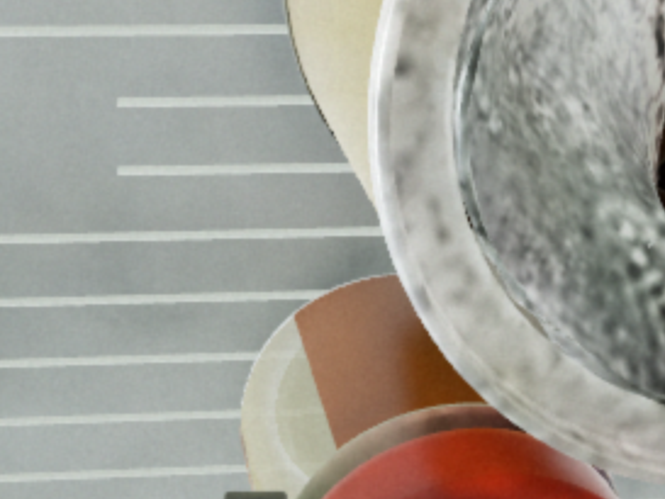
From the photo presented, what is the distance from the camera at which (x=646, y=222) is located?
0.16 m

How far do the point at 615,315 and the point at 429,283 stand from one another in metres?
0.02

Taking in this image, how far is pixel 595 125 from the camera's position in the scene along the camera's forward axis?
159 millimetres

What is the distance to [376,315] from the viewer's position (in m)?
0.20

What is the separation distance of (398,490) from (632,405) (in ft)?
0.09

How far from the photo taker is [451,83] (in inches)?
5.39

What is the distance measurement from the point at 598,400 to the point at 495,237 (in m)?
0.02

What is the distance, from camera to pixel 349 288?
20.7cm

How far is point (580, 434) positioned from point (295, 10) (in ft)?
0.21

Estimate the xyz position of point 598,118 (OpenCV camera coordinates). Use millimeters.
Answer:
(28, -14, 160)

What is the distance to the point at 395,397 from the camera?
0.585 feet

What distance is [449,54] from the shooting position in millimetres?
135

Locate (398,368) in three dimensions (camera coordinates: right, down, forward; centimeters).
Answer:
(0.8, 1.5, 18.4)

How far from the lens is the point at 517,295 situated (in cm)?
14.5

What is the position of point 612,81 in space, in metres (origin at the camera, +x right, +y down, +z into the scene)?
(0.030, -0.018, 0.164)

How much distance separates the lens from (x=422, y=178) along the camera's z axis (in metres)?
0.14
